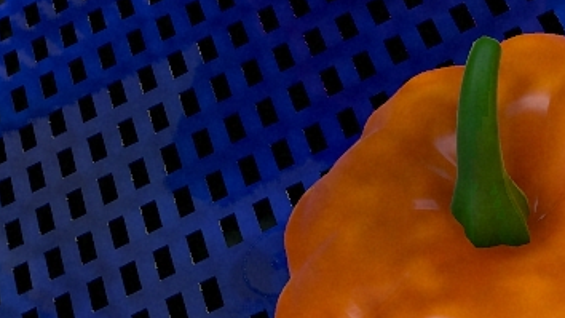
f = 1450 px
What's the as-the-crow-flies distance from the spot at pixel (x=423, y=253) to the spot at pixel (x=321, y=109), in inches? Answer in a sentence. -> The spot at pixel (x=423, y=253) and the spot at pixel (x=321, y=109) are 3.2 inches apart.
Give the depth of the spot at pixel (x=198, y=203) relative to the camera. In inches, please. Use a full sentence. -> The camera's distance to the spot at pixel (x=198, y=203) comes out to 11.2 inches.
Please tell me the depth of the spot at pixel (x=423, y=253) as seen from the camera. In inches, please. Answer in a sentence. -> Along the camera's viewing axis, the spot at pixel (x=423, y=253) is 8.2 inches out.
need distance the spot at pixel (x=75, y=197) to the spot at pixel (x=149, y=50)
In inches, please. Answer in a sentence. -> The spot at pixel (x=75, y=197) and the spot at pixel (x=149, y=50) sit about 1.4 inches from each other.
distance the spot at pixel (x=296, y=122) and the spot at pixel (x=334, y=98)
In inches, please. Answer in a sentence. -> The actual distance between the spot at pixel (x=296, y=122) and the spot at pixel (x=334, y=98) is close to 0.4 inches.
Depth of the spot at pixel (x=334, y=98) from the viewer, in inches? Answer in a sentence. -> Relative to the camera, the spot at pixel (x=334, y=98) sits at a depth of 11.3 inches.
At what distance from the camera does the spot at pixel (x=149, y=50) appear, in inches? Answer in a sentence. -> The distance between the lens and the spot at pixel (x=149, y=50) is 12.3 inches.
